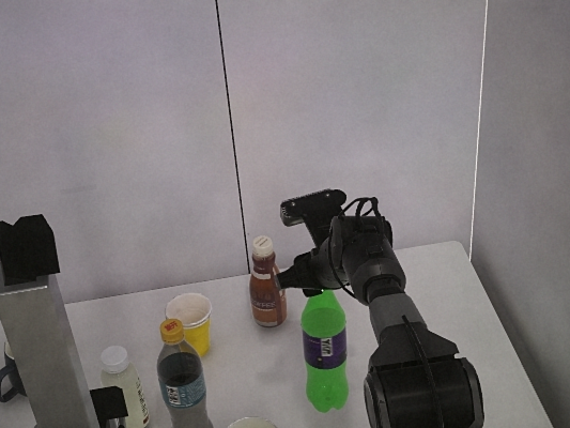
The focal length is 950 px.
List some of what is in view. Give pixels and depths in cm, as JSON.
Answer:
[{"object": "brown coffee bottle", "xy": [268, 303], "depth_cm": 152.6}, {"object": "nested yellow cup", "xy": [191, 310], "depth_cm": 153.0}, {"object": "cola bottle", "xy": [185, 376], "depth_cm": 126.0}, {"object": "green soda bottle", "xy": [323, 379], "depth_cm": 133.9}]

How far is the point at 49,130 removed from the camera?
4.734ft

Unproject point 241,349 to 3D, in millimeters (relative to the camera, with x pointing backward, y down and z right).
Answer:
(-1535, 218, -71)

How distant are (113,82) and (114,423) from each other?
696 millimetres

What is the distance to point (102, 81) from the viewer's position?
141.0 centimetres

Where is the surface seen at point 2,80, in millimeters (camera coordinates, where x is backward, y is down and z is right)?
(-1382, -194, -412)

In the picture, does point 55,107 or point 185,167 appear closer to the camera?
point 55,107

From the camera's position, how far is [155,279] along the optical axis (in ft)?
5.415

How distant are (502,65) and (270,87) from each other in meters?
0.349

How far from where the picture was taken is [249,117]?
1488 millimetres

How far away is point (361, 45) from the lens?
144.4 cm

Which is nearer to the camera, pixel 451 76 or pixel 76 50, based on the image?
pixel 76 50

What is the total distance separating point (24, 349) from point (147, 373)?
0.899 meters

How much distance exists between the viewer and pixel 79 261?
5.250 feet

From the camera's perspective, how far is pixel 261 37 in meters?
1.411

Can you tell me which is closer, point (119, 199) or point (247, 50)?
point (247, 50)

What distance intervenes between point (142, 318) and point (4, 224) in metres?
0.980

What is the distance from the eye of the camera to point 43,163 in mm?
1475
